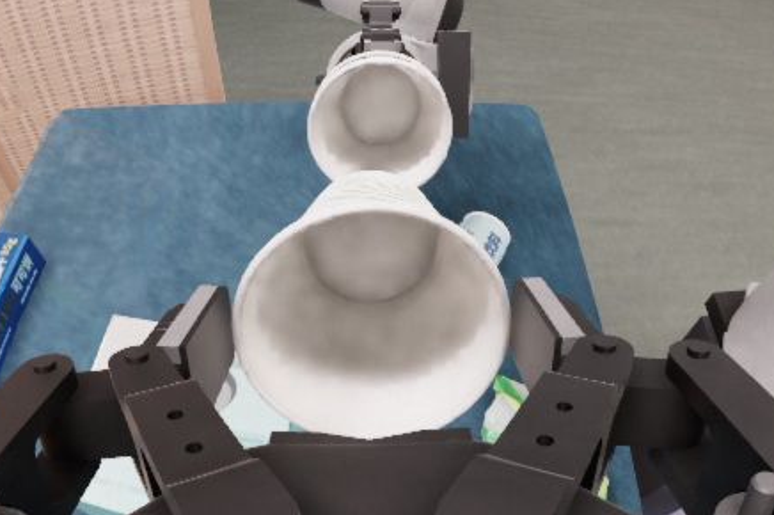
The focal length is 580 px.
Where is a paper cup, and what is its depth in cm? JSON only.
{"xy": [409, 109], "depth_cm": 36.1}
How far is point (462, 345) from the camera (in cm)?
17.0
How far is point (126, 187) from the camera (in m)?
0.670
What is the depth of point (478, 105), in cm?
78.4
